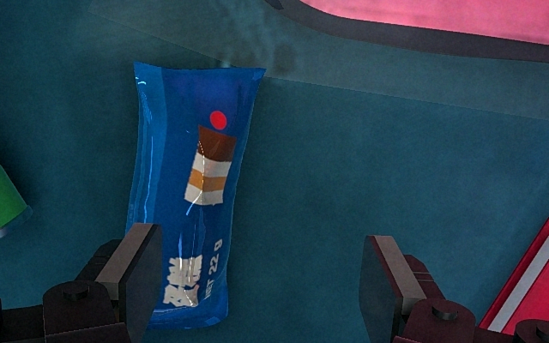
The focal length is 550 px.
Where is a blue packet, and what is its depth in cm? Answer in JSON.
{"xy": [203, 175], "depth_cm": 19.0}
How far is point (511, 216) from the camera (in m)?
0.246
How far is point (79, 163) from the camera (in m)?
0.240
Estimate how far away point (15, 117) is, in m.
0.235
